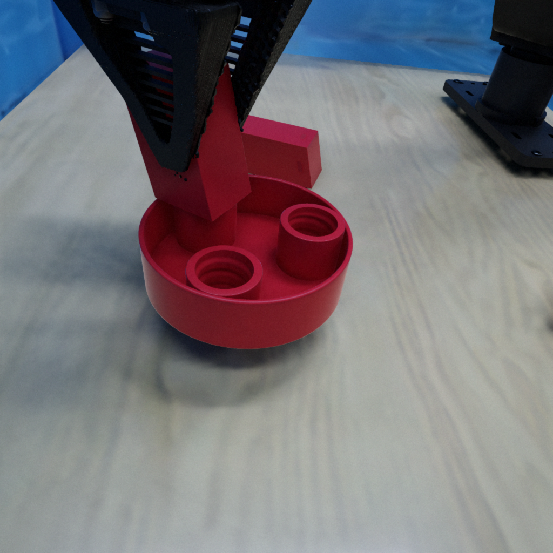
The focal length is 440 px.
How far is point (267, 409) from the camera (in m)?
0.209
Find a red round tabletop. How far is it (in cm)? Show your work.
Location: (271, 274)
Opposite edges: (144, 277), (352, 247)
Apparent size = sqrt((352 - 144)^2 + (277 - 247)^2) = 210 px
Physical size ≈ 9.8 cm
Depth = focal length * physical size / apparent size = 440 * 9.8 / 210 = 20.5 cm
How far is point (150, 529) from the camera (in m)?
0.167
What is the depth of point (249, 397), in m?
0.213
